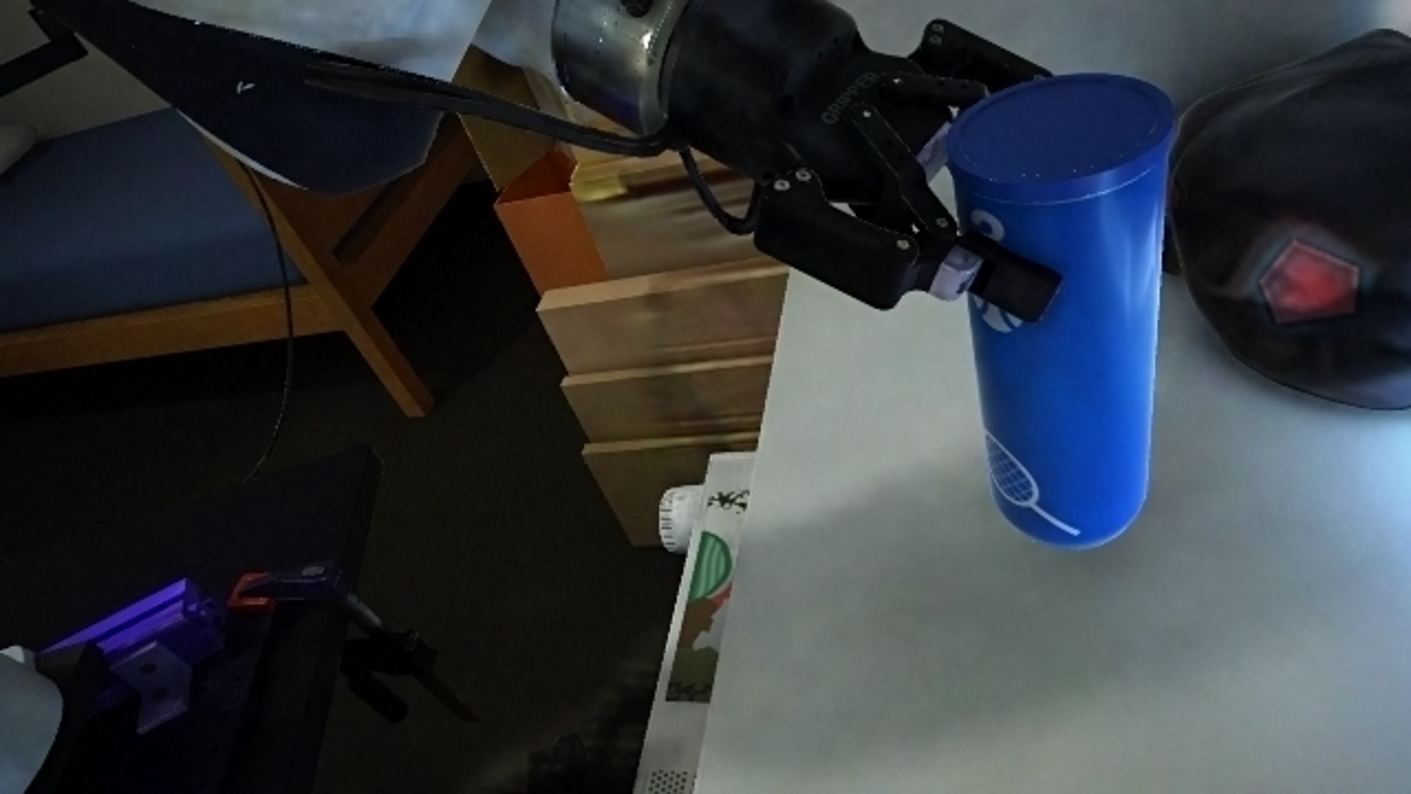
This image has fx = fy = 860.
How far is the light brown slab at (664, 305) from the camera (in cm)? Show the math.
Physical size ≈ 14.6 cm
Edge pixels: (660, 273), (673, 363)
Apparent size = √((673 − 660)² + (363 − 273)²) = 91 px
Distance from the camera = focal length × physical size / apparent size = 860 × 14.6 / 91 = 138.0 cm
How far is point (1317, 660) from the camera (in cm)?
37.7
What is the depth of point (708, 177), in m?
1.183
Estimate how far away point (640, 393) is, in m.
1.358
